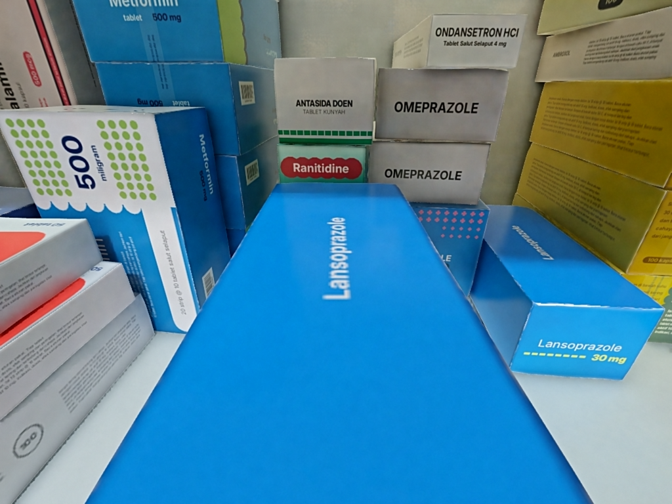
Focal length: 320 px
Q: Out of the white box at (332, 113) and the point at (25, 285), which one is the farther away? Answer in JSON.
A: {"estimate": "white box at (332, 113)"}
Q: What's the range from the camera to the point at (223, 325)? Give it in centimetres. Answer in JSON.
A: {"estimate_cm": 8.3}
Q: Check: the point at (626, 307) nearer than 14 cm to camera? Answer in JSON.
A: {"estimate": false}
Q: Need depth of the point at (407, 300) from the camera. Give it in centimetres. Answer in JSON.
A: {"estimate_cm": 9.3}
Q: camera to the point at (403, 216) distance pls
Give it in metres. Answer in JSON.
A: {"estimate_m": 0.152}
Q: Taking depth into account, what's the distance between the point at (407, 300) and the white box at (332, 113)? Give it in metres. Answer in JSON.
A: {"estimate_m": 0.172}
